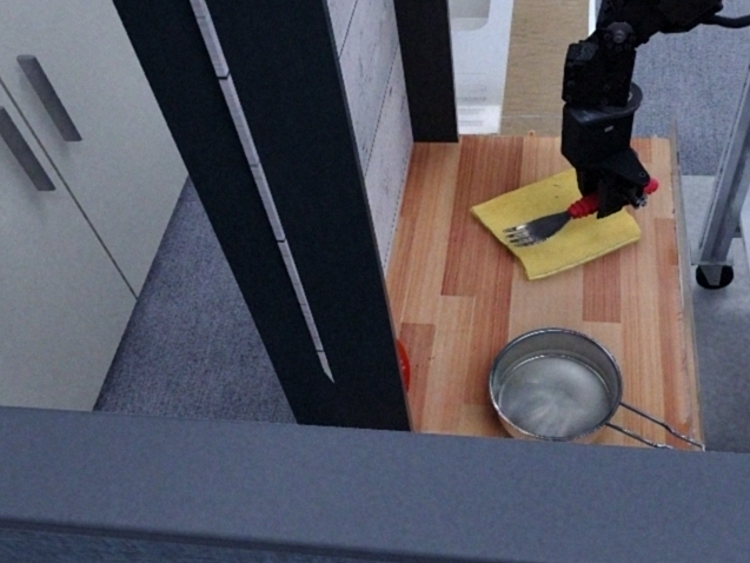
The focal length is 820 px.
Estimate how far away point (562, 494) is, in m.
0.334
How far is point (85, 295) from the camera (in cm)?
125.5
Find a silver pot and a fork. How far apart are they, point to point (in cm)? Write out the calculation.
Silver pot: pixel (582, 389), depth ≈ 63.5 cm
Fork: pixel (543, 229), depth ≈ 68.4 cm
Difference in the image plane ≈ 13.4 cm
Depth difference = 68.4 - 63.5 = 4.9 cm
Straight-line distance = √(difference in the image plane² + depth difference²) = √(13.4² + 4.9²) = 14.3 cm
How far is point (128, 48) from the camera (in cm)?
134.7
